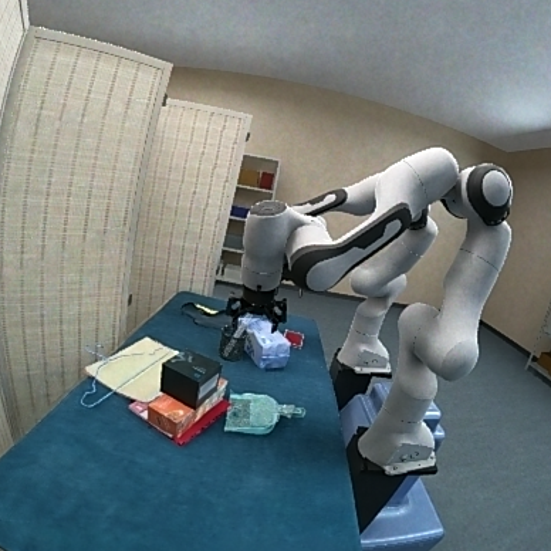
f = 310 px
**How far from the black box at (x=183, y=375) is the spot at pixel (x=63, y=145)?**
approximately 70.7 centimetres

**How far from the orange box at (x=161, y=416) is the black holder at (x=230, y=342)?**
approximately 41.9 centimetres

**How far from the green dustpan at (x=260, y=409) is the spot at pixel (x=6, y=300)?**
approximately 80.8 centimetres

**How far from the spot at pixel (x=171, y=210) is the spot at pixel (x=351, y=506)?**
approximately 138.8 centimetres

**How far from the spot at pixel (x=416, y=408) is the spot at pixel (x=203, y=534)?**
approximately 50.2 centimetres

